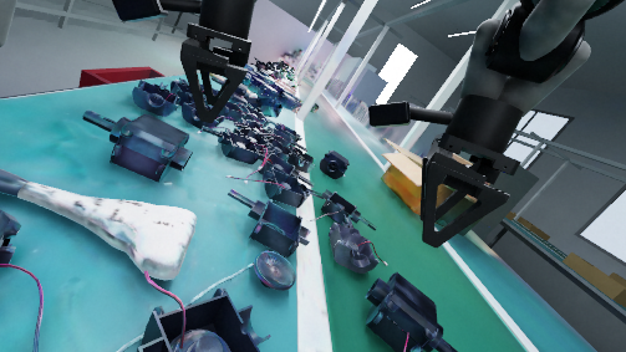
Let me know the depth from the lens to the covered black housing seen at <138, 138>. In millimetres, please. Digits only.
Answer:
306
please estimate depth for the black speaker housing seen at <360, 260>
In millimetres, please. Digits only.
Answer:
414
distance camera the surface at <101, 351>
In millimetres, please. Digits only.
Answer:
179
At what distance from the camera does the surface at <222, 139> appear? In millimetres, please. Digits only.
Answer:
489
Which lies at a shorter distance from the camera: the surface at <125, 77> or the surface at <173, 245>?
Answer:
surface at <173, 245>
